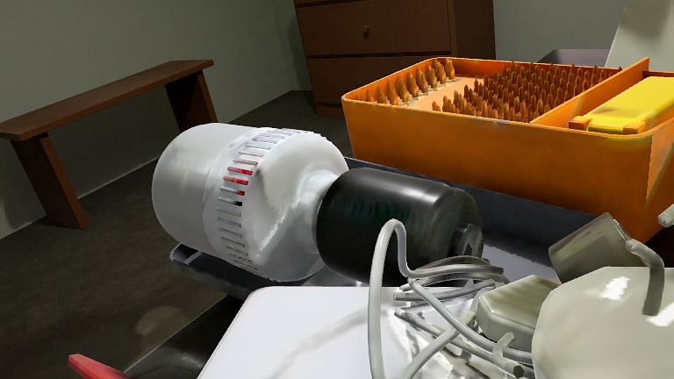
Prompt: Could you work out the distance between the spot at pixel (513, 103) and the white cylinder at (250, 186)?
(a) 13.1 cm
(b) 21.7 cm
Response: a

Prompt: Estimate how far from the lens the spot at pixel (635, 183) is.
(a) 17.8 cm
(b) 29.6 cm
(c) 49.0 cm
(d) 81.1 cm
Response: a

Prompt: does the spot at pixel (417, 155) exceed 40 cm in distance from the camera
(a) Yes
(b) No
Response: b

Prompt: is the camera less than 40 cm away from the white cylinder at (250, 186)
(a) Yes
(b) No
Response: a

Prompt: Work out how far the spot at pixel (608, 284) is from the camera's viewpoint.
(a) 16.0 cm
(b) 8.6 cm
Response: b

Prompt: As seen in the photo, which lies farther from the camera: the spot at pixel (354, 325) or the spot at pixel (513, 103)?
(a) the spot at pixel (354, 325)
(b) the spot at pixel (513, 103)
Response: b

Prompt: Need depth of the spot at pixel (240, 290) from the camera.
(a) 11.3 cm
(b) 20.1 cm
Response: b

Prompt: Let me know the depth of the spot at pixel (325, 332).
(a) 5.9 cm
(b) 42.4 cm
(c) 22.0 cm
(d) 11.4 cm
Response: d

